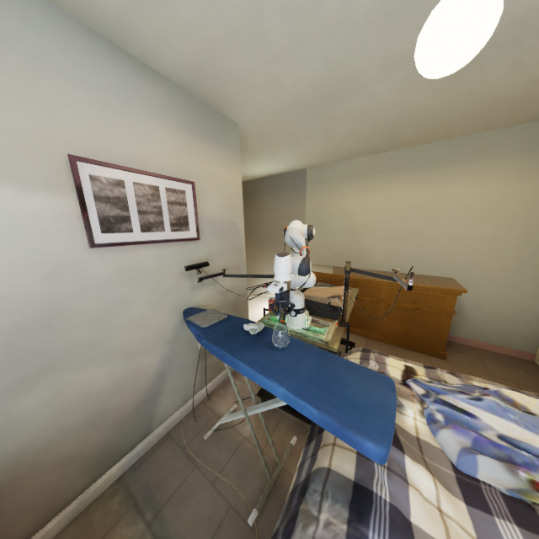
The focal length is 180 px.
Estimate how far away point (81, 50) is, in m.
0.82
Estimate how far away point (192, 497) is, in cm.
104.4
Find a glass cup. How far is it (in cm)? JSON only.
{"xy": [280, 336], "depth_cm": 91.2}
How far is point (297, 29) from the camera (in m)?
0.87
